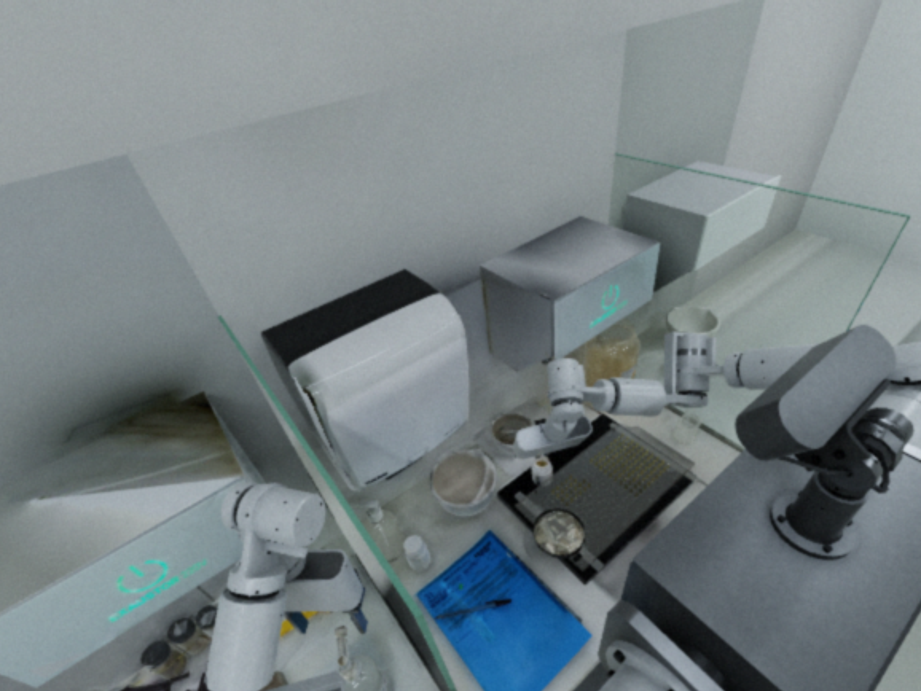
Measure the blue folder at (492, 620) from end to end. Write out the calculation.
Real size ≈ 30.7 cm
Edge pixels: (444, 570), (551, 681)
Size in the image = √((551 - 444)² + (681 - 570)²) = 154 px
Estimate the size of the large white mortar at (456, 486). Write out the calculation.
Real size ≈ 16.7 cm
Edge pixels: (435, 497), (495, 467)
Size in the image = √((495 - 435)² + (497 - 467)²) = 67 px
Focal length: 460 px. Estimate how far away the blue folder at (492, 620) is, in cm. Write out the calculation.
Depth = focal length × real size / size in the image = 460 × 30.7 / 154 = 91.7 cm
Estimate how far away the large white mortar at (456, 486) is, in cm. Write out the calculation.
Depth = focal length × real size / size in the image = 460 × 16.7 / 67 = 114.7 cm
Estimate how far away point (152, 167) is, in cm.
58.1
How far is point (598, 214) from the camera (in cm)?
116.7
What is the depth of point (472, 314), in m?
1.064
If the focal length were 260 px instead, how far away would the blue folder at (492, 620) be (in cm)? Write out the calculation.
Depth = focal length × real size / size in the image = 260 × 30.7 / 154 = 51.8 cm
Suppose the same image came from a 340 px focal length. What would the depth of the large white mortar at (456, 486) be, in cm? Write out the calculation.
Depth = focal length × real size / size in the image = 340 × 16.7 / 67 = 84.7 cm
